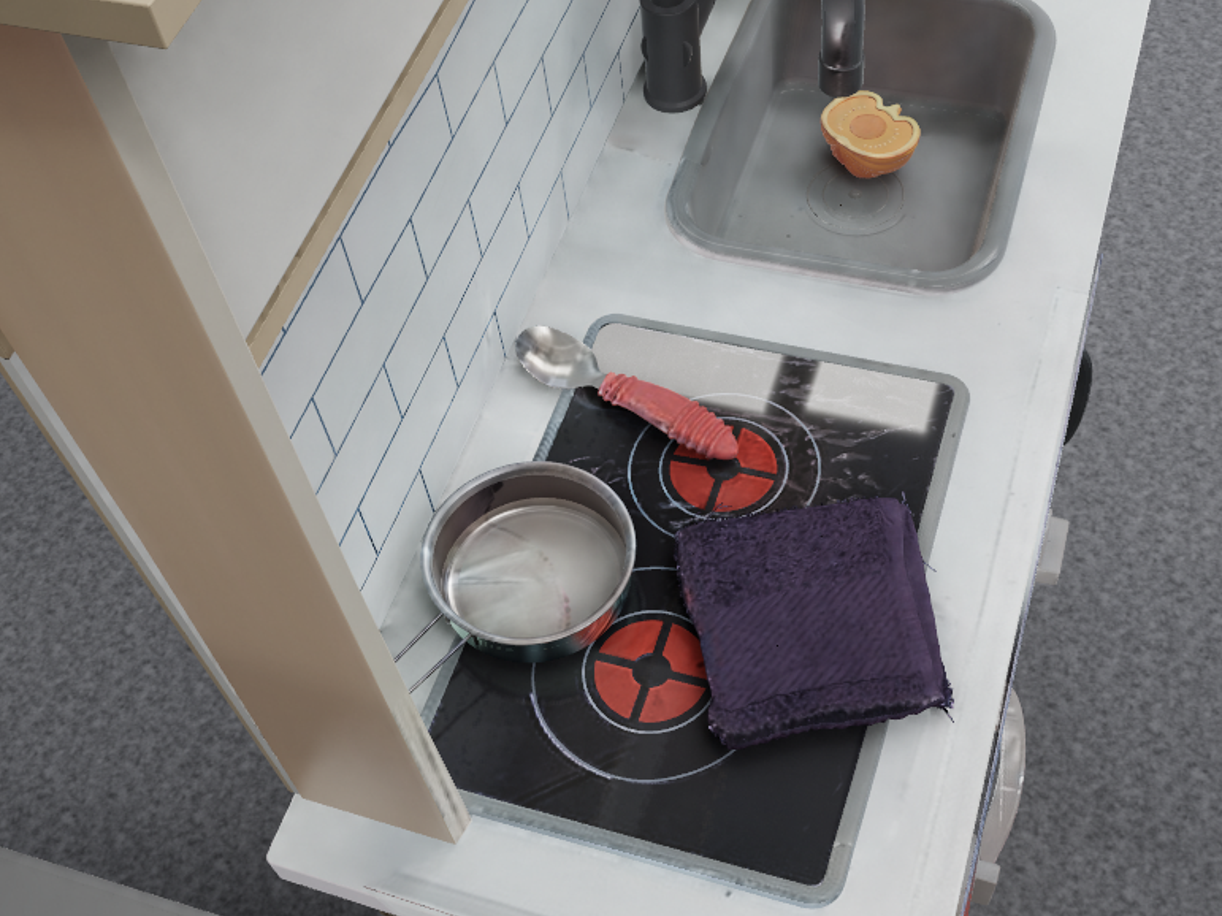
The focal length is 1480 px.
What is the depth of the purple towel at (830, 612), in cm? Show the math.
Real size ≈ 10.4 cm
Edges: (696, 630), (930, 600)
Apparent size = sqrt((930 - 696)^2 + (630 - 600)^2) = 236 px
Depth = focal length * real size / apparent size = 1480 * 10.4 / 236 = 65.2 cm
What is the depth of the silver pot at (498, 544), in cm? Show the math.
Real size ≈ 9.5 cm
Edges: (426, 586), (635, 537)
Apparent size = sqrt((635 - 426)^2 + (586 - 537)^2) = 215 px
Depth = focal length * real size / apparent size = 1480 * 9.5 / 215 = 65.4 cm
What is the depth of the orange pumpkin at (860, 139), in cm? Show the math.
Real size ≈ 4.8 cm
Edges: (839, 161), (896, 104)
Apparent size = sqrt((896 - 839)^2 + (161 - 104)^2) = 81 px
Depth = focal length * real size / apparent size = 1480 * 4.8 / 81 = 87.7 cm
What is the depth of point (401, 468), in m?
0.665
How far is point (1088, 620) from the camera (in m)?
1.367
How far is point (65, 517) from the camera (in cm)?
154.4
